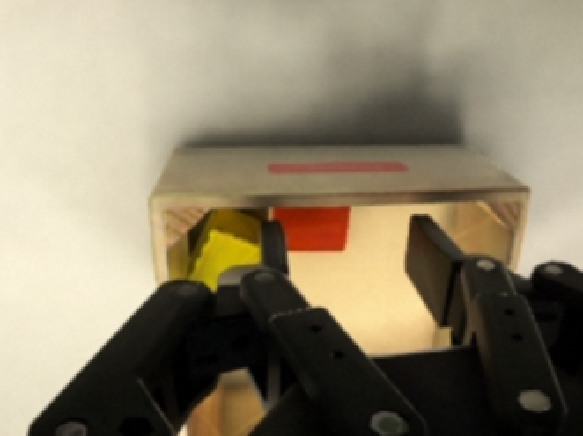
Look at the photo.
Quick one: depth of the spot at pixel 41,55? Answer in a sentence.
=> From where the picture was taken, the spot at pixel 41,55 is about 19.2 cm away.
So how far away from us is the spot at pixel 576,204 in this picture? Answer in a sentence.
=> The spot at pixel 576,204 lies at roughly 24.2 cm from the camera.
Give me the range from the camera to the spot at pixel 249,136. Answer in a sentence.
=> The distance between the lens and the spot at pixel 249,136 is 21.4 cm.
Which has the lower depth value, the spot at pixel 448,11 or the spot at pixel 175,361? Answer in a sentence.
=> Between the spot at pixel 448,11 and the spot at pixel 175,361, the one that comes first in depth is the spot at pixel 175,361.
